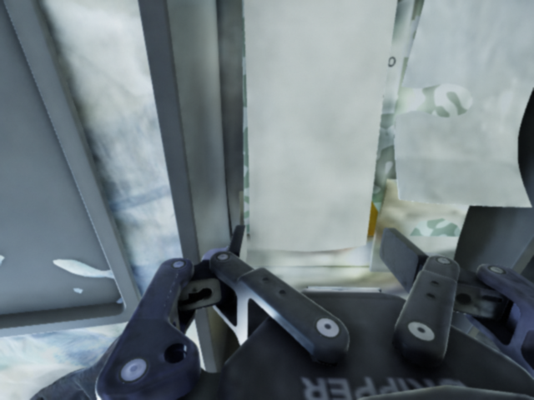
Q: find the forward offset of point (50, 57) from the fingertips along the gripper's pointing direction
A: About 3.2 cm
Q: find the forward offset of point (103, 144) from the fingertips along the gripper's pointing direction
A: About 6.2 cm
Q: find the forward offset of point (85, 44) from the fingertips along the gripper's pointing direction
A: About 4.5 cm
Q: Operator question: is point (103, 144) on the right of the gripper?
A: No
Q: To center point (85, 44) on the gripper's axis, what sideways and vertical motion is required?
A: 16.1 cm left, 12.6 cm up
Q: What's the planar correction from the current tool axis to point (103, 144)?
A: 17.4 cm left, 5.4 cm up
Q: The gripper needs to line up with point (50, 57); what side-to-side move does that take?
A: 17.8 cm left
